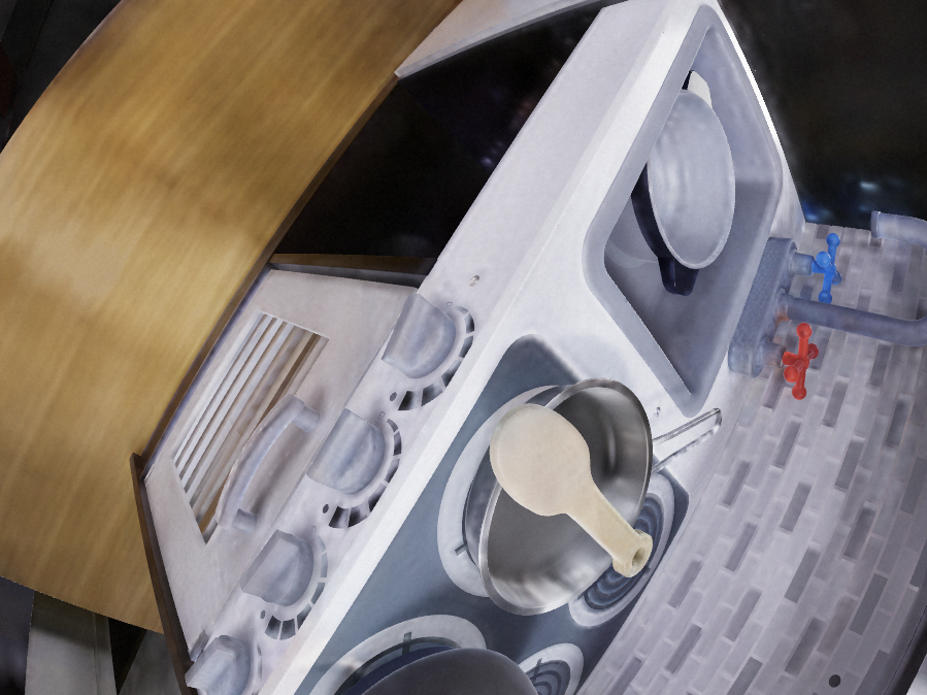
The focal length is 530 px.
teleop here, will the hob knob located at (423, 344) fit between the pads at 1 centimeter open?
Nope
Give me the range from the camera to the red tap handle located at (803, 358). No need to be exact.
31 centimeters
